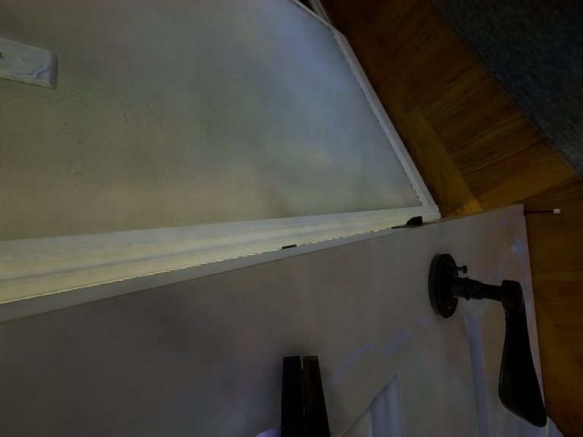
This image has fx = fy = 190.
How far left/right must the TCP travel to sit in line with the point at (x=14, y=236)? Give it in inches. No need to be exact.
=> 13 inches left
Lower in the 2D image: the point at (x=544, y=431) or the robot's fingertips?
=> the point at (x=544, y=431)
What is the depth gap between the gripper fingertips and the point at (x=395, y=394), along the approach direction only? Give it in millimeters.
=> 46 millimeters
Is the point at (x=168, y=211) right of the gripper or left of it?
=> left
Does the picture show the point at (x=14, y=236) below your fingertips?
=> no
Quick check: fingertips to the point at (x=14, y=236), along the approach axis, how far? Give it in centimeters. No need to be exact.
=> 14 centimeters
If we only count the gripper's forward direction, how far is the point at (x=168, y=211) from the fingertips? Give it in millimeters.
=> 239 millimeters
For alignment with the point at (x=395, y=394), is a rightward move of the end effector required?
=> yes
